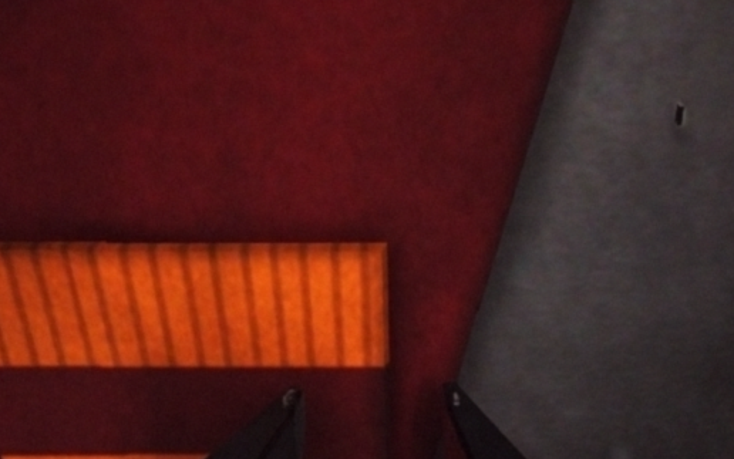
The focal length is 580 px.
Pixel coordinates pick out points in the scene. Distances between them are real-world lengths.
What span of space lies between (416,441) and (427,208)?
6.8 cm

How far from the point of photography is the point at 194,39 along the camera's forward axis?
124mm

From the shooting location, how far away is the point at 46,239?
0.142 meters

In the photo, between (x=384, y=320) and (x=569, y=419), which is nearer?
(x=384, y=320)

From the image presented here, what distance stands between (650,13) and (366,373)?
0.106m

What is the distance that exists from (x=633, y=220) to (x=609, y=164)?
0.054 ft

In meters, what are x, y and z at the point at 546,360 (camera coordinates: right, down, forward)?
(0.049, 0.036, 0.155)

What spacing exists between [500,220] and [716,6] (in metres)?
0.066

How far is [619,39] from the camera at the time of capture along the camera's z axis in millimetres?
128

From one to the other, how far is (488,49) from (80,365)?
12.4 cm

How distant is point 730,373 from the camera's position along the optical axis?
0.154 meters

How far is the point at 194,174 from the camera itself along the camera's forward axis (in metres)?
0.133

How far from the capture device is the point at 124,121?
13.0 cm

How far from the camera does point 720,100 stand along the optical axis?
0.430ft

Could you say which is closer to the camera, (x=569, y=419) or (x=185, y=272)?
(x=185, y=272)

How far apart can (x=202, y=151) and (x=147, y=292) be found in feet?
0.120

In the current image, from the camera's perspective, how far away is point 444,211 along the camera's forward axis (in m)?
0.133

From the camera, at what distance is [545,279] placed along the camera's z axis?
147 mm

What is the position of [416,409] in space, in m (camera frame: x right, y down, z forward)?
(0.013, 0.048, 0.154)

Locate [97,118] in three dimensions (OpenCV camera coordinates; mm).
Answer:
(-58, -24, 130)

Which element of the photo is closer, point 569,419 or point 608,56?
point 608,56
